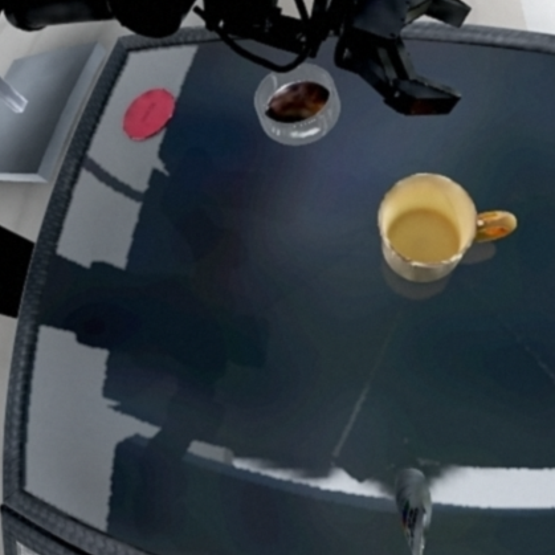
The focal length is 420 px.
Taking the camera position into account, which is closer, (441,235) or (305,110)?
(441,235)

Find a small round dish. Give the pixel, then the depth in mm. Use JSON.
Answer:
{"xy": [278, 101], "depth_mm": 511}

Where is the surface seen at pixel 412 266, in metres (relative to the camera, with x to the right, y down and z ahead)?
(0.125, -0.009, 0.373)

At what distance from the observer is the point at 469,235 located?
356mm

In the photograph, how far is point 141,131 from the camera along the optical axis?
1.907 ft

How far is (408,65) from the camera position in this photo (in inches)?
11.02

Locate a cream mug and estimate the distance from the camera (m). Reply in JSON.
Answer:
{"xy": [431, 217], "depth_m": 0.440}

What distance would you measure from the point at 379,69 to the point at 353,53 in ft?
0.081

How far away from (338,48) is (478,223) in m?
0.209

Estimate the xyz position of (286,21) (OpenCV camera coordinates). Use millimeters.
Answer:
(1, -233, 335)

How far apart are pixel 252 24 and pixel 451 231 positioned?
300 mm

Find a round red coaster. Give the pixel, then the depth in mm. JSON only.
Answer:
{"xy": [146, 114], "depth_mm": 588}

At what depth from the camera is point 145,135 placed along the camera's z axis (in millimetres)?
577

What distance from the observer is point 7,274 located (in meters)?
0.657

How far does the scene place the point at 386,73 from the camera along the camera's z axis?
11.14 inches

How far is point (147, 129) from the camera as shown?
1.900ft

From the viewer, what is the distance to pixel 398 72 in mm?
293

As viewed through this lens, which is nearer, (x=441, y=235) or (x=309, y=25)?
(x=309, y=25)

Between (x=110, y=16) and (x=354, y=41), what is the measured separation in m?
0.241

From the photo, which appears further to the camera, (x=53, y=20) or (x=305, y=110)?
(x=305, y=110)
